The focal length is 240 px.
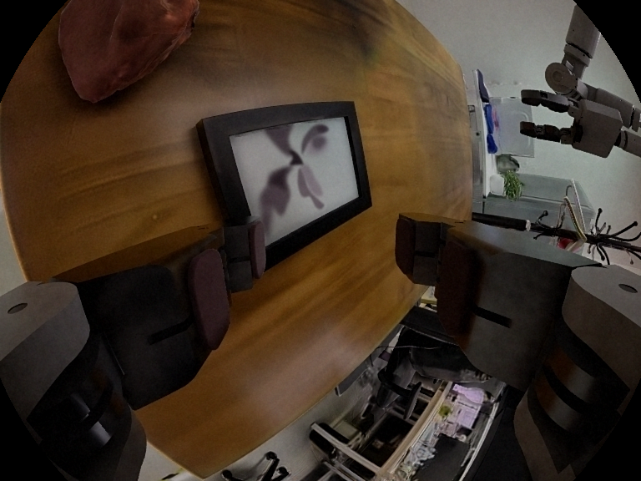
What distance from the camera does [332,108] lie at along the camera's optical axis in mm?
196

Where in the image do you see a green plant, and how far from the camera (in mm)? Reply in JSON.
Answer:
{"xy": [496, 181], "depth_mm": 984}

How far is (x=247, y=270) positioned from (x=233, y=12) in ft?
0.66

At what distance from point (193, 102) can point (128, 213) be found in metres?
0.08

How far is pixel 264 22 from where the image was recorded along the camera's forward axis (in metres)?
0.14

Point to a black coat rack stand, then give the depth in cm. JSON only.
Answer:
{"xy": [589, 237], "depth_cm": 58.3}

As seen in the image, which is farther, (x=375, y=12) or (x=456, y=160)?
(x=456, y=160)

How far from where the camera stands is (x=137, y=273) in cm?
4.1

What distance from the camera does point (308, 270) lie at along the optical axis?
22.8cm

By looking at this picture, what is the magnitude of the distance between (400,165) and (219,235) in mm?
300

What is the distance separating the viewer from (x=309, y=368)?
254mm

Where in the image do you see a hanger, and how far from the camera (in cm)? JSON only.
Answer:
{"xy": [565, 197], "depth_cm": 58.9}

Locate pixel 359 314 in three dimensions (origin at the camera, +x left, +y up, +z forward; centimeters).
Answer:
(-5.2, -9.8, 30.7)

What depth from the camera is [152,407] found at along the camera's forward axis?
12.8 cm

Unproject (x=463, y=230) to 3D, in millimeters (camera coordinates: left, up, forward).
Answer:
(-50, 3, 74)

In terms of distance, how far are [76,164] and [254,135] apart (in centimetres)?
12.4

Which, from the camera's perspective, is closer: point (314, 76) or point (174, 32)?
point (174, 32)

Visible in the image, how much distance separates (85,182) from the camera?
8.9 cm

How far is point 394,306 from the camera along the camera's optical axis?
1.256 ft

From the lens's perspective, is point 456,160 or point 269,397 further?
point 456,160
